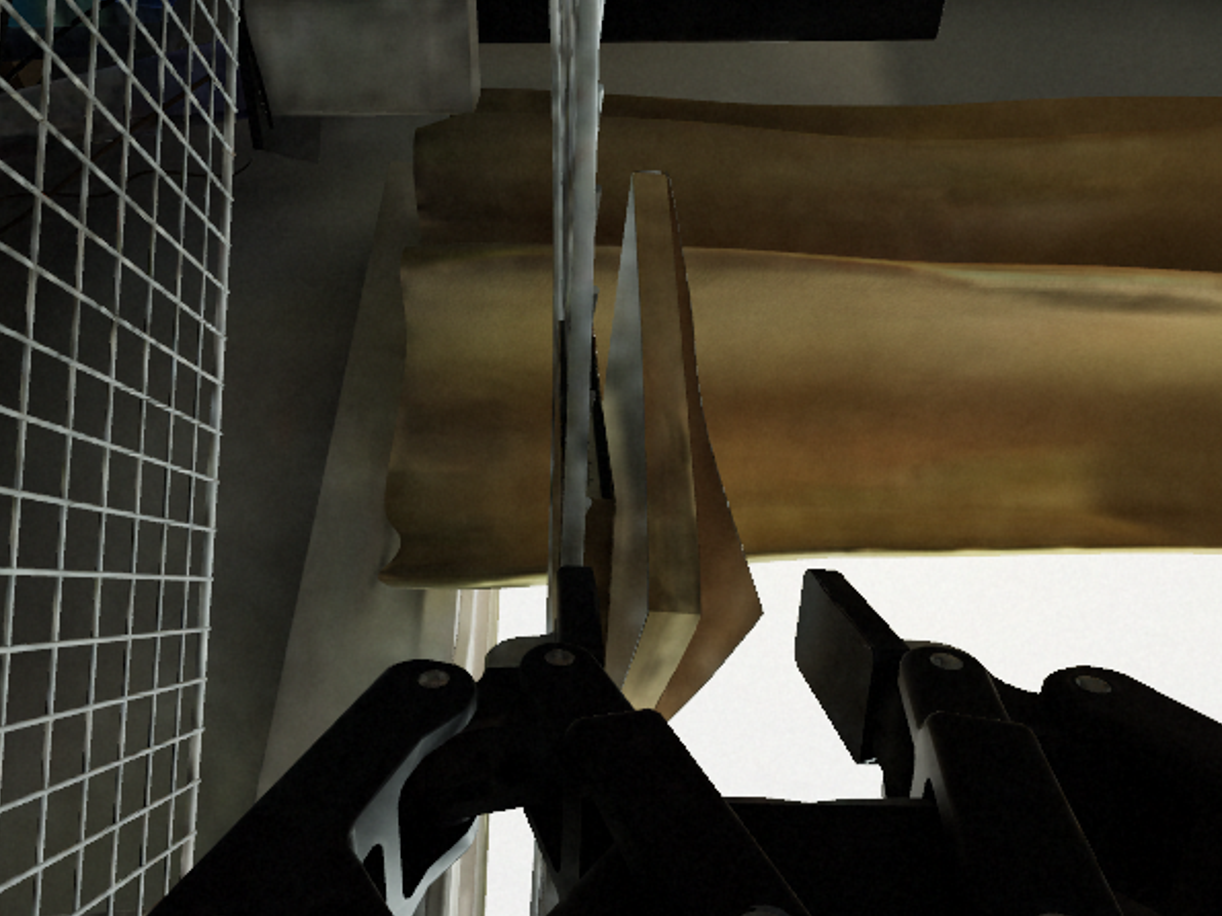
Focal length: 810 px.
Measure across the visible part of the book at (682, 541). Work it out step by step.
True size ≈ 12.6 cm
Edges: (680, 238), (684, 706)
Apparent size = sqrt((684 - 680)^2 + (706 - 238)^2) = 468 px
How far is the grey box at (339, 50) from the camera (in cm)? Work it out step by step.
True size ≈ 20.7 cm
Edges: (254, 50), (478, 50)
Apparent size = 478 - 254 = 224 px
Depth = focal length * true size / apparent size = 810 * 20.7 / 224 = 74.9 cm
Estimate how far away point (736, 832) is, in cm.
7.9
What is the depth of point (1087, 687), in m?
0.114
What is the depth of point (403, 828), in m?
0.118
